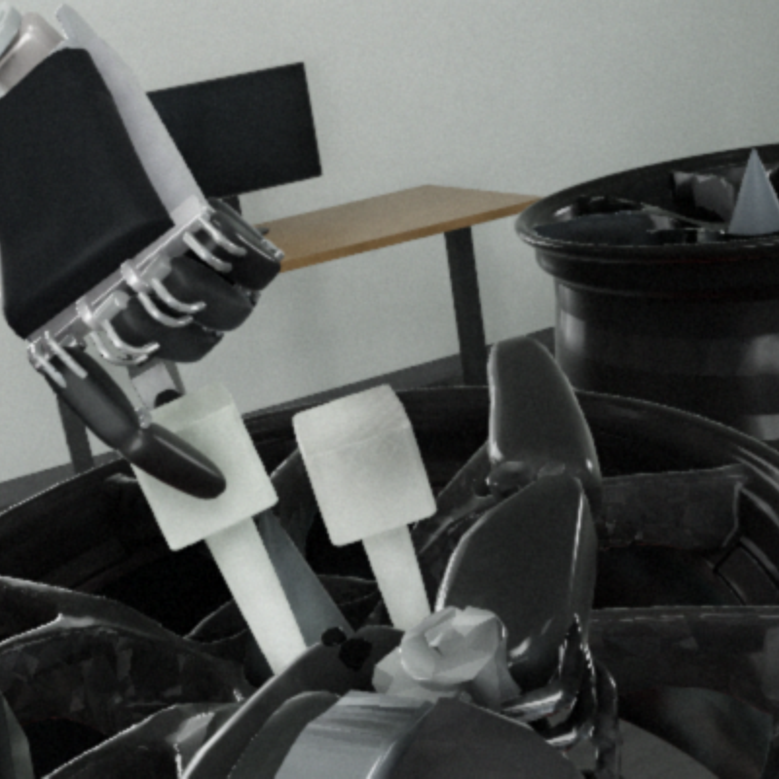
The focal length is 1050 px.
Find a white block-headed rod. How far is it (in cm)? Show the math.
Position in the image: (380, 489)
Edge pixels: (327, 529), (432, 494)
Size in pixels = sqrt((432 - 327)^2 + (529 - 494)^2) = 111 px
Actual size ≈ 4.1 cm
Depth = focal length * actual size / size in pixels = 1050 * 4.1 / 111 = 38.8 cm
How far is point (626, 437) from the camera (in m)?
0.54
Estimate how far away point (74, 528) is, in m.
0.62
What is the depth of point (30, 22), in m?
0.38
